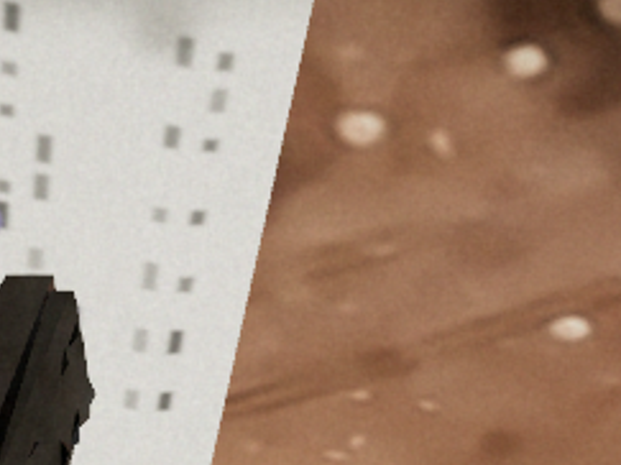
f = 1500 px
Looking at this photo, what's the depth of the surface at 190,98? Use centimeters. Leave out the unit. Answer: 18.9
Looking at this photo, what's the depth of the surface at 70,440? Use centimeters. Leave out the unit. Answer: 13.8
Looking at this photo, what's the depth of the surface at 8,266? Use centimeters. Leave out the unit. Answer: 21.5
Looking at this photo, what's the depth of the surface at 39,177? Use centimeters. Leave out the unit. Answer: 20.2
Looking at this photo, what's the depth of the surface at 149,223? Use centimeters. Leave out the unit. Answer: 20.6
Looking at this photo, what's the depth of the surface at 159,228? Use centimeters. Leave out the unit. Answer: 20.6
